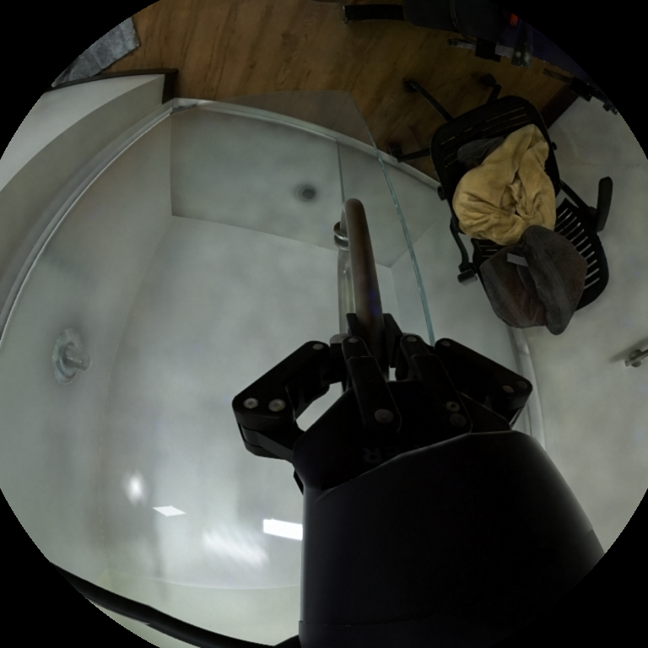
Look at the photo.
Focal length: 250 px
How much distance separates the camera from the yellow towel at 498,213? Round it. Tell me briefly.
=> Depth: 60 centimetres.
Can you tell if the dark towel at 537,278 is more than 20 centimetres away from the camera? (yes/no)
=> Yes.
How far away from the viewer does the black chair at 481,113 sit? Round it. Tell me briefly.
=> 39 centimetres from the camera.
What is the depth value of point 515,240? Round it. Tell me briefly.
=> Depth: 61 centimetres.
Of point 504,445 and point 497,148, which is a longer way from the camera? Answer in a sentence.
=> It would be point 497,148.
is point 316,40 further away than 21 centimetres from cam
(yes/no)
=> Yes.
